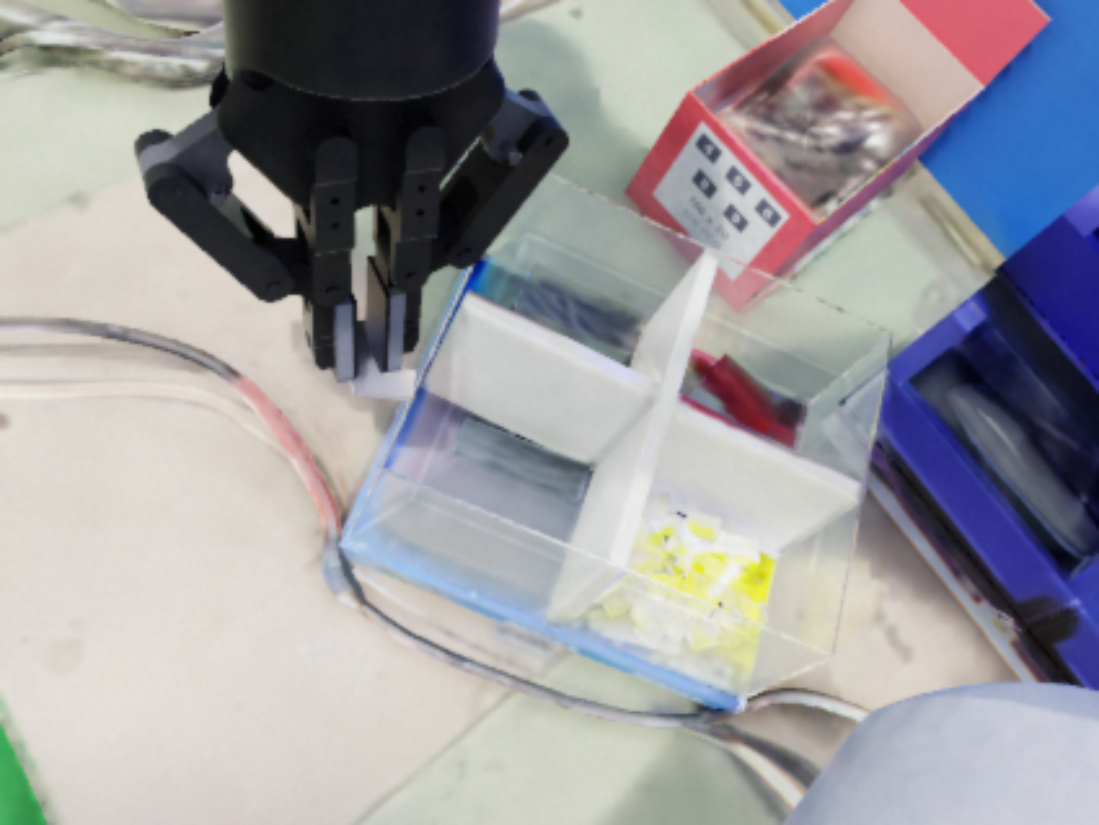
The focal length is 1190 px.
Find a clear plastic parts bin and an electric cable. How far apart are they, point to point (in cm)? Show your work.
Clear plastic parts bin: pixel (608, 404), depth ≈ 50.5 cm
Electric cable: pixel (332, 572), depth ≈ 49.5 cm
Gap across the image ≈ 13.3 cm
Depth gap = 50.5 - 49.5 = 1.0 cm
Total distance = √(gap across the image² + depth gap²) = √(13.3² + 1.0²) = 13.3 cm
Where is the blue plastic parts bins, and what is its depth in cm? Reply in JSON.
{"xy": [901, 443], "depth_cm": 55.4}
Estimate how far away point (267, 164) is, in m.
0.34
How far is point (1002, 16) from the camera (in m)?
0.65
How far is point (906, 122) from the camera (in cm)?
67.0
